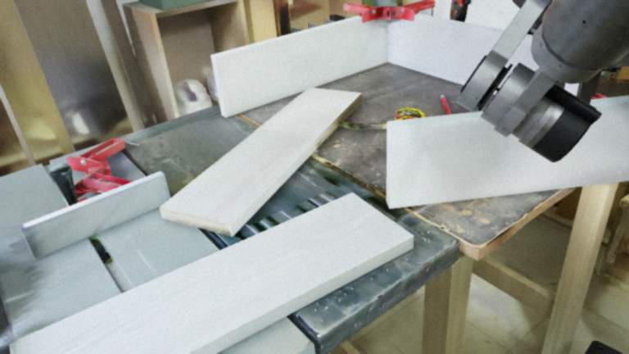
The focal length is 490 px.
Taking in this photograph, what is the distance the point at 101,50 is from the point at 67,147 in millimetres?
376

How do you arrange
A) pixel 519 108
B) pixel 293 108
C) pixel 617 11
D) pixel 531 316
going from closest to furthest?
pixel 617 11, pixel 519 108, pixel 293 108, pixel 531 316

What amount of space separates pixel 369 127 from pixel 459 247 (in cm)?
33.8

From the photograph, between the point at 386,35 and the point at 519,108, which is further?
the point at 386,35

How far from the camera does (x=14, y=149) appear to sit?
1614 mm

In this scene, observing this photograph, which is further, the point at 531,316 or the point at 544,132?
the point at 531,316

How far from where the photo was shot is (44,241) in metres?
0.632

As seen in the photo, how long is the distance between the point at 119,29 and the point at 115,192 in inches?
51.38

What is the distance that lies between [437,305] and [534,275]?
3.894 ft

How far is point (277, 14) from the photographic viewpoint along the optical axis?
5.736ft

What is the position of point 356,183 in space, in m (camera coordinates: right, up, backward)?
(0.065, -0.009, -0.749)

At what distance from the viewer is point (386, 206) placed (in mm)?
675

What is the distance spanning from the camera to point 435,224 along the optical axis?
2.078 feet

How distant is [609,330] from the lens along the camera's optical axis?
154.0 cm

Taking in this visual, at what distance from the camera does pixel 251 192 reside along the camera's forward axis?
69.4 centimetres

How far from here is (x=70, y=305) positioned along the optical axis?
0.558 meters

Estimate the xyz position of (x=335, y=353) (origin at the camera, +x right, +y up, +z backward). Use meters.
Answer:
(0.051, -0.435, -1.197)
